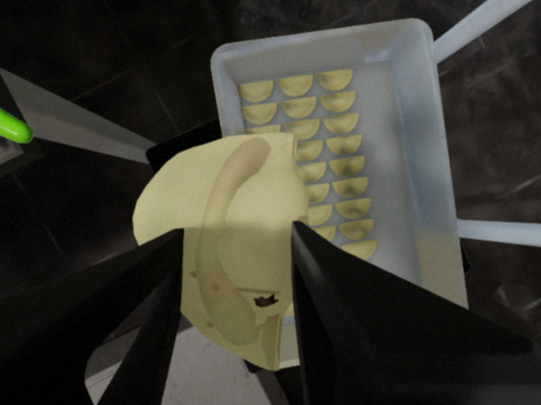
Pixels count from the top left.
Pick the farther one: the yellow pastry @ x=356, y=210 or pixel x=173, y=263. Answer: the yellow pastry @ x=356, y=210
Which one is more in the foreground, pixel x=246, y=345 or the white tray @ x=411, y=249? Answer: pixel x=246, y=345
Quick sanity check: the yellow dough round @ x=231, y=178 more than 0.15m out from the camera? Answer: no
